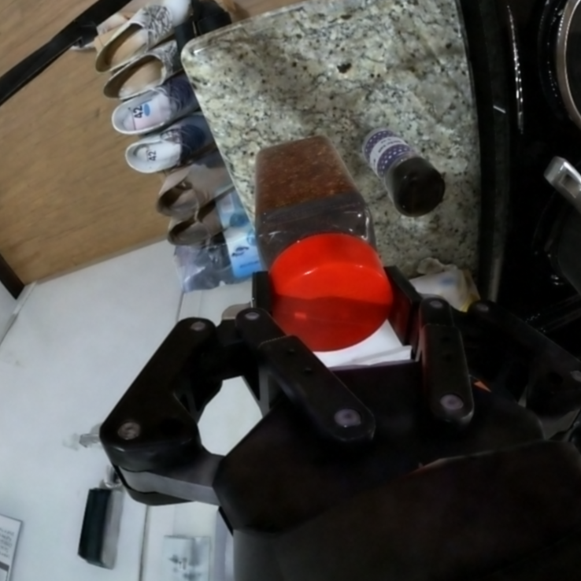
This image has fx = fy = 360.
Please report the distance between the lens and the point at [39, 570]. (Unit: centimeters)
47.1 cm
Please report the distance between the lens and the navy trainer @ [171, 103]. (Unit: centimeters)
59.1 cm
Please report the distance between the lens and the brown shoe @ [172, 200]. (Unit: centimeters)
72.6 cm
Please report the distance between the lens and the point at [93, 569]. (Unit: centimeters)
47.8 cm
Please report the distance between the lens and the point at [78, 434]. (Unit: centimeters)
73.9 cm
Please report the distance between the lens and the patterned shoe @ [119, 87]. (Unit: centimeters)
59.0 cm
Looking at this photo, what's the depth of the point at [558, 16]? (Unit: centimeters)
19.9 cm
